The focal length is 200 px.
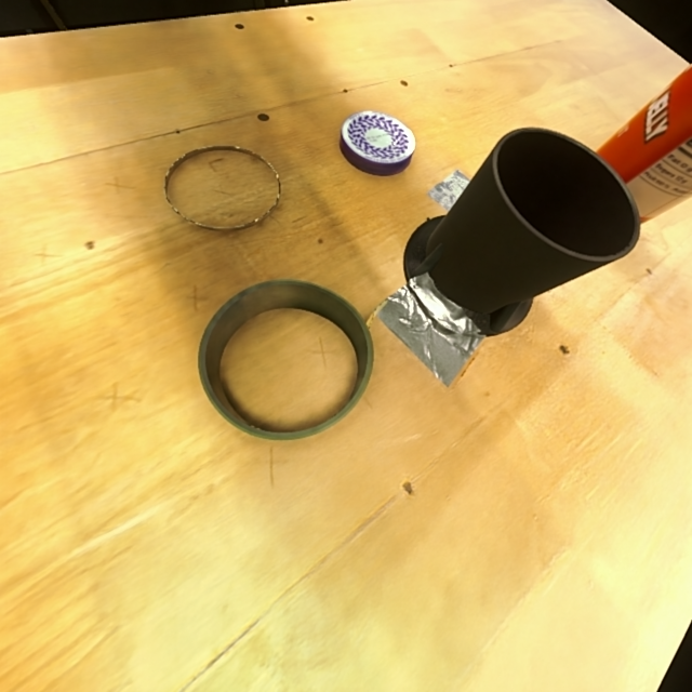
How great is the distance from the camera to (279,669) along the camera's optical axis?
0.090 m

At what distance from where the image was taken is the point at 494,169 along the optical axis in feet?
0.301

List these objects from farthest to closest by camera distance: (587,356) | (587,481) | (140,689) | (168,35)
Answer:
(168,35) → (587,356) → (587,481) → (140,689)

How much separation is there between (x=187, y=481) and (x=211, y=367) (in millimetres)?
59

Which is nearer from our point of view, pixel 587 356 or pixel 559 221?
pixel 559 221

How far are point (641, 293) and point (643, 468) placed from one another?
14.7cm

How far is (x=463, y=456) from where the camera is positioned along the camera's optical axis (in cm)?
12.3

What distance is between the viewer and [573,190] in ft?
0.392

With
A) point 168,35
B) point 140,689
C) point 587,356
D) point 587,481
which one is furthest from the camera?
point 168,35

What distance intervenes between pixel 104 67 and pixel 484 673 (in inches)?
18.66

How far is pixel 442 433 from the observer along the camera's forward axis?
0.411 ft

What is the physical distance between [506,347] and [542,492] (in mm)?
90

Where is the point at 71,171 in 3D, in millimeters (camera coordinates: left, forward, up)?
(188, 140, 120)

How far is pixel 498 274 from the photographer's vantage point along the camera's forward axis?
0.351 feet

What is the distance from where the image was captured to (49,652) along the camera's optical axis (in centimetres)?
8.3

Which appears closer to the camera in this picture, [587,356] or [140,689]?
[140,689]

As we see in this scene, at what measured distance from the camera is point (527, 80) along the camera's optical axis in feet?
0.819

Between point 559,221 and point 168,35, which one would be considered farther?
point 168,35

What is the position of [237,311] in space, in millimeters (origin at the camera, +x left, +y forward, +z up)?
(60, 112, 19)

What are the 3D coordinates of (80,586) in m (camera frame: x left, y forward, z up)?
(0.115, 0.089, -0.104)

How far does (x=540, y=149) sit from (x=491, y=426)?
16.1cm

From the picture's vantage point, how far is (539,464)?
128mm

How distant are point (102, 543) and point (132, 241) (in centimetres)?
16.4
